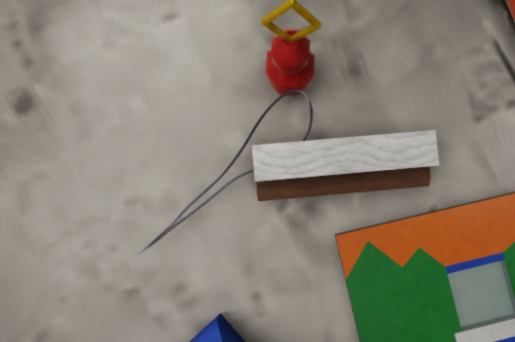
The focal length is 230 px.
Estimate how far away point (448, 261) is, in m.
0.149
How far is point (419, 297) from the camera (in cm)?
14.7
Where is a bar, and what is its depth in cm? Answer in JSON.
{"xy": [404, 150], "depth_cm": 13.0}
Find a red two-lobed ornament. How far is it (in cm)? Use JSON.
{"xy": [289, 58], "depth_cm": 11.5}
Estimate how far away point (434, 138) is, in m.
0.131
